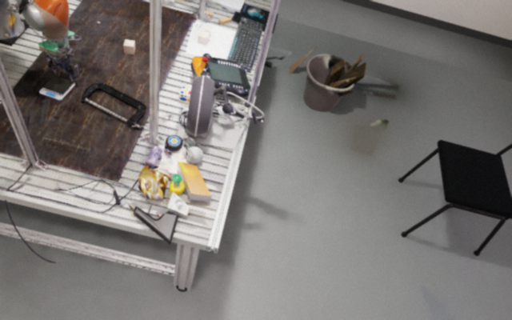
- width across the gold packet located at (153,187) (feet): 0.4
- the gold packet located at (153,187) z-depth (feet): 5.4
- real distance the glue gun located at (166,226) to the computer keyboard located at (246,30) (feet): 4.4
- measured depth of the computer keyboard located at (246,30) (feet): 7.9
